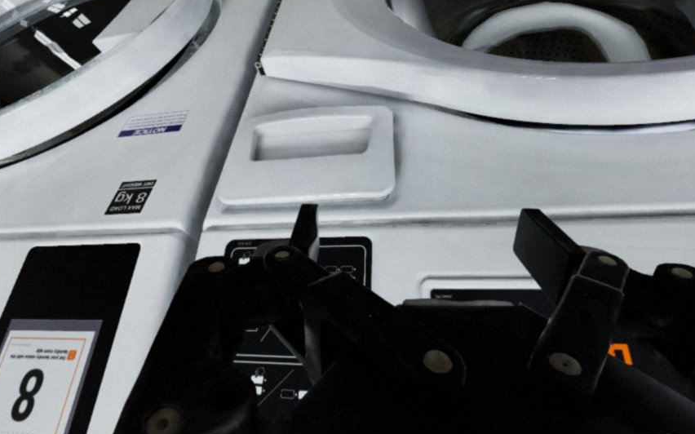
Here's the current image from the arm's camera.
Is the surface at x=599, y=331 farther from the camera than the surface at x=566, y=282, or is it the other way around? -> It's the surface at x=566, y=282.
Compute the depth of the surface at x=288, y=170 in camera coordinates. Measure in cm. -> 28 centimeters from the camera.
What is the true 3D distance from the surface at x=343, y=394 to the surface at x=159, y=44? Measure in cm. -> Approximately 45 centimeters.
Which object, the surface at x=343, y=394 or the surface at x=159, y=44, has more distance to the camera? -> The surface at x=159, y=44 is more distant.
The surface at x=566, y=282 from the surface at x=50, y=5, distance? Measure in cm. -> 88 centimeters or so.
Note to self: check how much farther the surface at x=50, y=5 is from the camera than the surface at x=368, y=361. Measure in cm. -> 55 centimeters.
